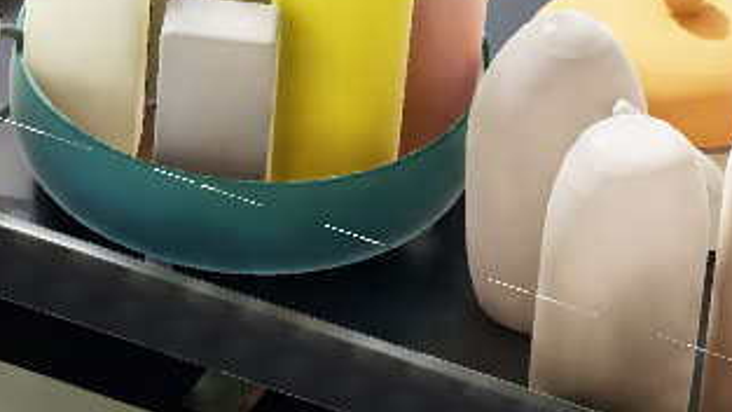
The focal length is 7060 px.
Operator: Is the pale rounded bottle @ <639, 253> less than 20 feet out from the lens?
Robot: yes
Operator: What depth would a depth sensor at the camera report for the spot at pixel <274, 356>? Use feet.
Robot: I'd say 12.8 feet.
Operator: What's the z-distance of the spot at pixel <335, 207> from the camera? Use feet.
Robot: About 12.9 feet.
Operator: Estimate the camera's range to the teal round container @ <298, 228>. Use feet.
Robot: Its depth is about 12.9 feet.
